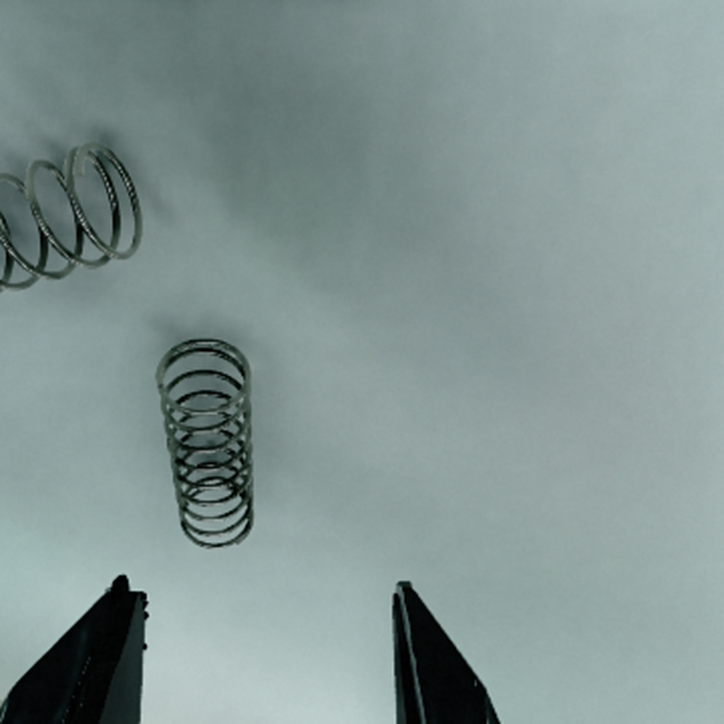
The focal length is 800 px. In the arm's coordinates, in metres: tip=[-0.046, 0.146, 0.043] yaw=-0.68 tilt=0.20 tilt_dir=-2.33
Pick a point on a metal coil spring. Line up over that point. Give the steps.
Metal coil spring: at (216, 411)
Where the gripper would land: (276, 349)
Offset right in the picture: about -0.009 m
Offset up in the picture: about 0.003 m
Picture right, in the arm's axes = (cos(yaw), sin(yaw)) = (cos(-0.68), sin(-0.68)) = (0.778, -0.629)
Picture up, in the arm's axes = (-sin(yaw), cos(yaw)) = (0.629, 0.778)
Move = offset right * picture right + offset up * picture up = -0.009 * (0.778, -0.629) + 0.003 * (0.629, 0.778) = (-0.005, 0.008) m
Target = tip + move = (-0.046, 0.146) + (-0.005, 0.008) = (-0.051, 0.154) m
Distance to move = sqrt((-0.005)^2 + 0.008^2) = 0.009 m
Already lined up (within 0.02 m)? 0.009 < 0.02, so yes
